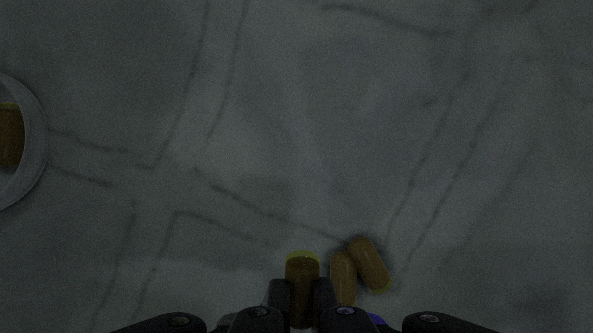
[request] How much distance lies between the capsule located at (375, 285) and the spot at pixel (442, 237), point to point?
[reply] approximately 39 millimeters
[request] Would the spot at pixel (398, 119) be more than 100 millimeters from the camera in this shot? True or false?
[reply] true
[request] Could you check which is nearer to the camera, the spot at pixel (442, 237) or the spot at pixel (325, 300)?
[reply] the spot at pixel (325, 300)
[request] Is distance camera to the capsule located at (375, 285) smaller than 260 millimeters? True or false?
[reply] true
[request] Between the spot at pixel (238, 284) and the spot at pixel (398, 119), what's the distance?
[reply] approximately 109 millimeters
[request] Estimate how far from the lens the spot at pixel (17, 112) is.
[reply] approximately 159 millimeters
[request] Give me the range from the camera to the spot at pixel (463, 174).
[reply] approximately 169 millimeters
